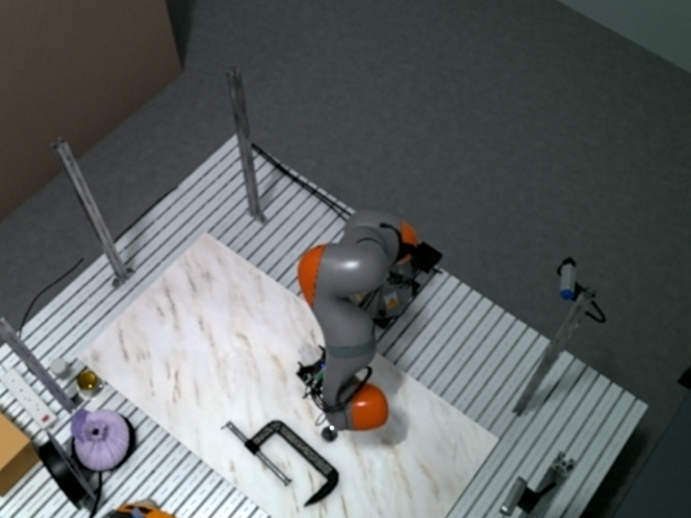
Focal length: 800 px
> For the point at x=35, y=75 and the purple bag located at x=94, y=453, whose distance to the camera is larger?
point at x=35, y=75
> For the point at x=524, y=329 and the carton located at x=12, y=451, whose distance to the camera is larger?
point at x=524, y=329
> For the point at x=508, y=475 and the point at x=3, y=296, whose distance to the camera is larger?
point at x=3, y=296
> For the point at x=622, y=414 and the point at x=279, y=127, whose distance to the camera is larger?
point at x=279, y=127
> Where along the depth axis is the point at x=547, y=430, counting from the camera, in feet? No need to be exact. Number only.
8
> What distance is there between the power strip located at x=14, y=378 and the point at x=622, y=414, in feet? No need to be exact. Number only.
6
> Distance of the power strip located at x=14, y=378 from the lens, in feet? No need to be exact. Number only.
8
